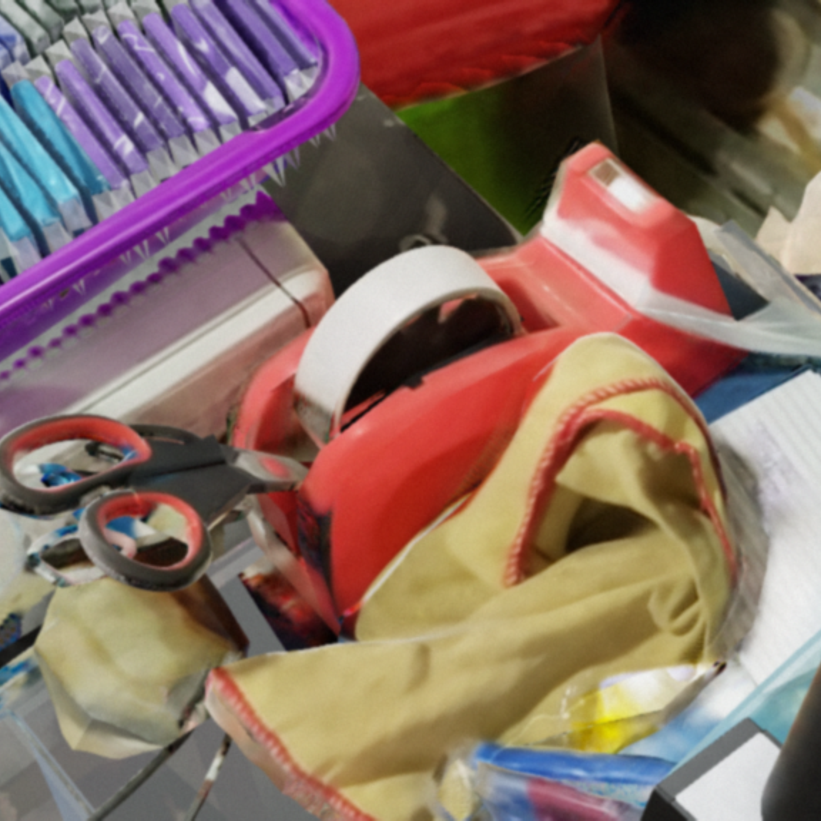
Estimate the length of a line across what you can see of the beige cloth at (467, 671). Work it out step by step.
True span ≈ 20.4 cm
Opposite edges: (312, 813), (716, 446)
Span in the image = √((716 − 312)² + (813 − 446)²) = 546 px
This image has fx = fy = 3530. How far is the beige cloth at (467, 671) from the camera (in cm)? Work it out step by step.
Depth = focal length × true span / span in the image = 3530 × 20.4 / 546 = 131.9 cm
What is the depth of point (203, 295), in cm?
135.7
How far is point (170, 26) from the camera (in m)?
1.394
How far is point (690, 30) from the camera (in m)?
2.782
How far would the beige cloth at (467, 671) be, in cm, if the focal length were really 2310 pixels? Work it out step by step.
Depth = focal length × true span / span in the image = 2310 × 20.4 / 546 = 86.3 cm
